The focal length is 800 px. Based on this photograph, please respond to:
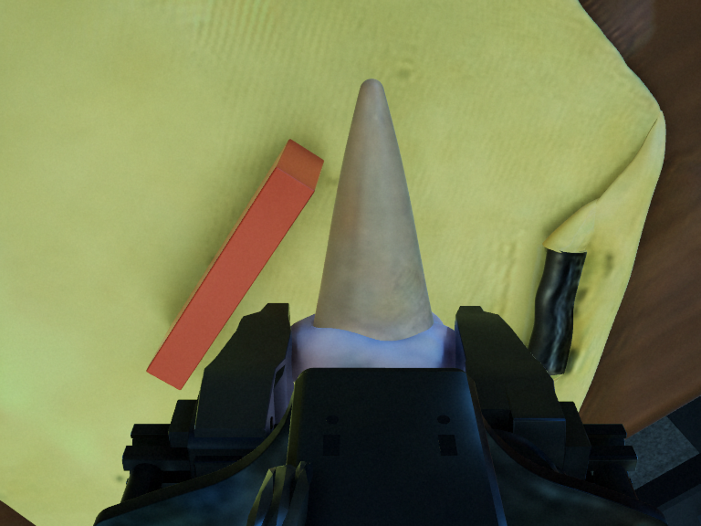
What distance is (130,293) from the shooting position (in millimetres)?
286

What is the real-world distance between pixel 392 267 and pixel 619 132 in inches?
4.36

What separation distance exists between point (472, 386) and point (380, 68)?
0.475 ft

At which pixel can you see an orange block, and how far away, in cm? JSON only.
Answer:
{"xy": [244, 244], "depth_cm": 24.1}

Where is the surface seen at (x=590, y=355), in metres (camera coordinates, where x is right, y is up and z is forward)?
(0.083, -0.032, 0.274)

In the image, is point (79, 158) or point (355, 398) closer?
point (355, 398)

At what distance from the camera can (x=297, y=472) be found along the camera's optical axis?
3.90 inches

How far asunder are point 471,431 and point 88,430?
0.791 ft

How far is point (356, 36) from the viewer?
24.0 centimetres

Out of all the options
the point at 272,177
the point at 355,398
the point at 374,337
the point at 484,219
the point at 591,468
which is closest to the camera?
the point at 355,398

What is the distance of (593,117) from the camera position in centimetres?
24.5

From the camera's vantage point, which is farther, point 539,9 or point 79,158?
point 79,158

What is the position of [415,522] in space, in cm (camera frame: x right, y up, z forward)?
(0.8, -3.1, 9.6)

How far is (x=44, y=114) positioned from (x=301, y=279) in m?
0.100

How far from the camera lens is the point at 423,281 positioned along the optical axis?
18.2 centimetres

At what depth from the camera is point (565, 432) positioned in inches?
5.76

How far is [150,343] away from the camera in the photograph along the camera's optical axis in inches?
11.60

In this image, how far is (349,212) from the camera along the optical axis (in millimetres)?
176
